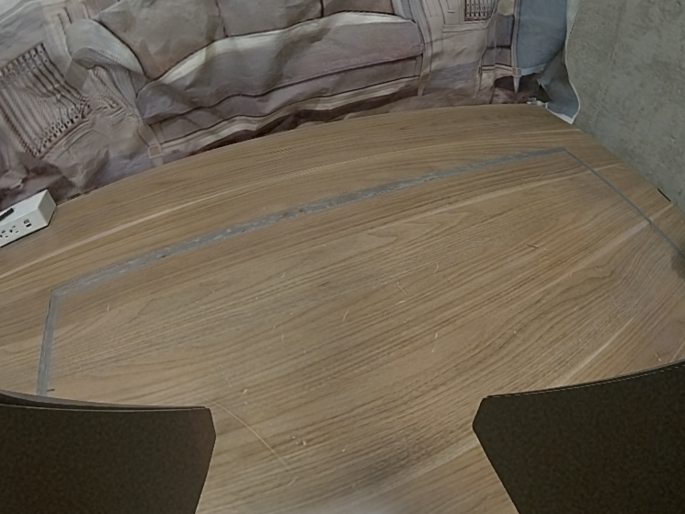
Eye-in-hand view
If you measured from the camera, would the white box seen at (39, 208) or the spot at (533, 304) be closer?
Pretty sure it's the spot at (533, 304).
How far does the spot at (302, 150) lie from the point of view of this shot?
Around 23.3 inches.
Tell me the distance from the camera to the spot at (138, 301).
Somewhere near 13.8 inches.
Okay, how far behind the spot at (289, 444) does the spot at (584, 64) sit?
That's about 17.4 inches.
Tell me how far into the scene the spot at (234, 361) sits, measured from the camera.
About 12.0 inches from the camera.
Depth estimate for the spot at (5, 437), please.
Around 0.6 inches.
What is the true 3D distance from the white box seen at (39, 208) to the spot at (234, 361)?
They're about 19.6 inches apart.
